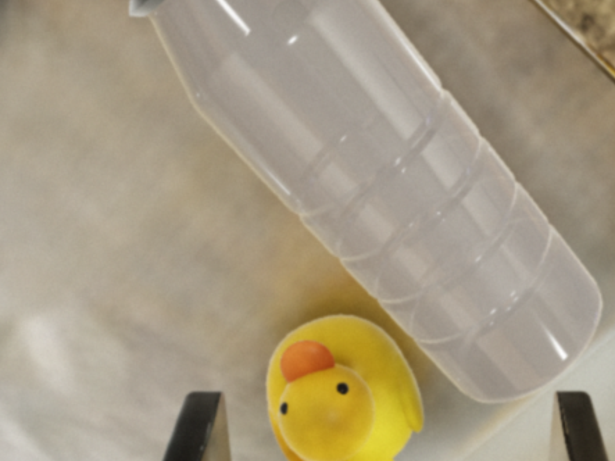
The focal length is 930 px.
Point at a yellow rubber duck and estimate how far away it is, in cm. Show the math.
Pixel: (375, 401)
Opposite edges: (269, 365), (410, 436)
Span in pixels = √((410 - 269)² + (436 - 365)²) = 158 px
Real span ≈ 6.7 cm
Depth = focal length · real span / span in pixels = 930 · 6.7 / 158 = 39.4 cm
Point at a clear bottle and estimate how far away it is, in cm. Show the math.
Pixel: (446, 227)
Opposite edges: (278, 196), (435, 74)
Span in pixels = √((435 - 278)² + (196 - 74)²) = 199 px
Real span ≈ 6.6 cm
Depth = focal length · real span / span in pixels = 930 · 6.6 / 199 = 30.8 cm
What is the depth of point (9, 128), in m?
0.358
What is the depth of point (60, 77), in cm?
34.6
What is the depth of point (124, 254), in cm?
38.9
